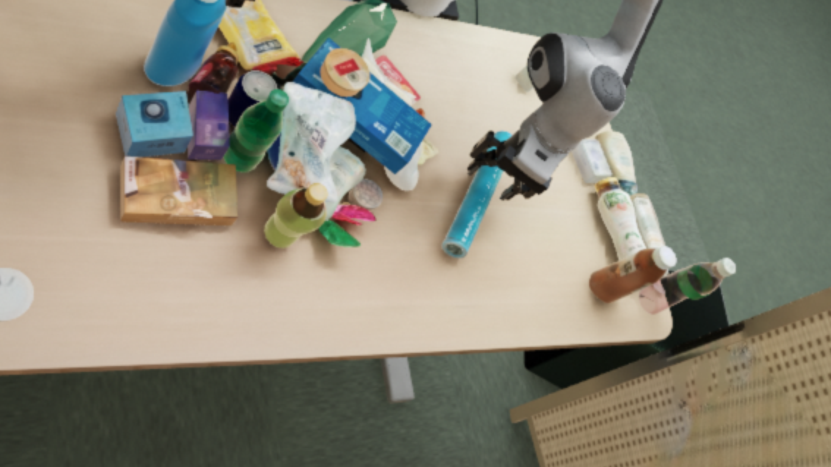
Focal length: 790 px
The estimated distance from the light blue box near column 150, row 136 to the white bottle near column 629, row 240 is 0.91 meters.
To grasp the light blue box near column 150, row 136, the gripper must open about 0.10 meters.
Between the blue tube near column 452, row 245 and the blue pump bottle near column 169, row 69, the distance is 0.55 meters.
